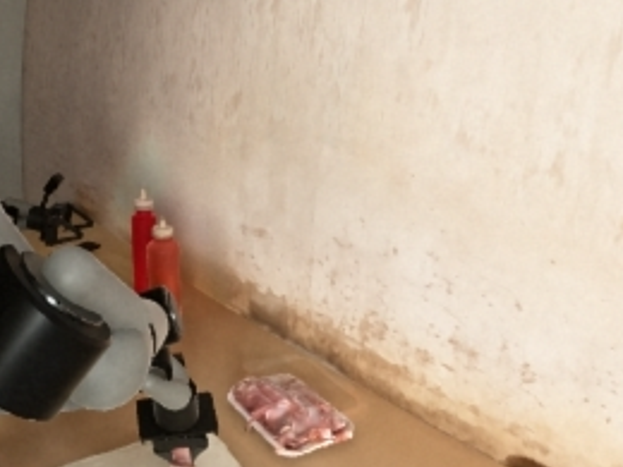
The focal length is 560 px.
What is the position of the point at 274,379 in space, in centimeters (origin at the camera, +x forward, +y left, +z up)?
(96.2, 7.0, -25.6)

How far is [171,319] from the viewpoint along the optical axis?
0.554 meters

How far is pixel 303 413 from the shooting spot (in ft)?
2.780

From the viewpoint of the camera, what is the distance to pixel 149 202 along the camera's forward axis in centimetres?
121.0

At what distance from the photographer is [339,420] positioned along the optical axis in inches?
33.50

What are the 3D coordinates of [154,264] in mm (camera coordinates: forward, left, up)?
(1078, 313, -55)

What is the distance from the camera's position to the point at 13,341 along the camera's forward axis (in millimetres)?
256

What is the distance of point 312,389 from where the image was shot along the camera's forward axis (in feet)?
3.072

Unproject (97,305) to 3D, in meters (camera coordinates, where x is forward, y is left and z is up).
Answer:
(0.308, 0.126, -0.038)

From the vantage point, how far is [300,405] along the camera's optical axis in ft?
2.822

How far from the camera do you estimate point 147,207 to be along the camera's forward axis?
3.961 ft

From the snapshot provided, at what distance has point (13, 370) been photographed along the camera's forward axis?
25.6 centimetres
